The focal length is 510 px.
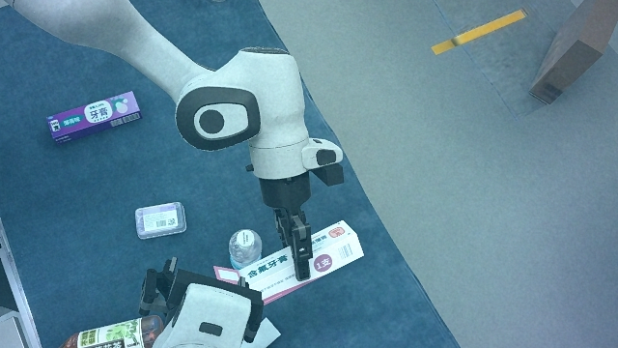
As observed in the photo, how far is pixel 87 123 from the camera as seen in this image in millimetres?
1081

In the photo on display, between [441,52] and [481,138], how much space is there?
0.435m

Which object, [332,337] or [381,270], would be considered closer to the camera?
[332,337]

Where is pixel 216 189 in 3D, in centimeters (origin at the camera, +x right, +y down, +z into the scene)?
(-19.8, 3.4, 109.3)

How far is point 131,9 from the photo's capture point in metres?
0.684

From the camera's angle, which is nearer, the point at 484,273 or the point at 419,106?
the point at 484,273

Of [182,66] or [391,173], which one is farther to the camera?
[391,173]

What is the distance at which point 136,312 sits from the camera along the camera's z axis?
97.9cm

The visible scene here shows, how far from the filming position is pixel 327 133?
1.176 m

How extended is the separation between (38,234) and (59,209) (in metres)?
0.062

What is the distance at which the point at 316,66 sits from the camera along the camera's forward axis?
2138mm

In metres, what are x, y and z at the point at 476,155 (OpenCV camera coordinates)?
(0.677, -0.076, 2.057)

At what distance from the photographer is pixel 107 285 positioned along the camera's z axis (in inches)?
39.05

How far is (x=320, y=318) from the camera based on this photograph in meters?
1.013

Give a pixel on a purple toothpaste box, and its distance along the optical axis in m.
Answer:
(118, 112), 1.099 m

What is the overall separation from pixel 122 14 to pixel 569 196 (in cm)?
189.9

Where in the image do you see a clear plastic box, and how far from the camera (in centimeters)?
[154,222], 102.5 centimeters

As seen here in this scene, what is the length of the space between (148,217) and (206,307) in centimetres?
59.8

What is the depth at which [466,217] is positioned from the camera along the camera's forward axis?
6.380ft
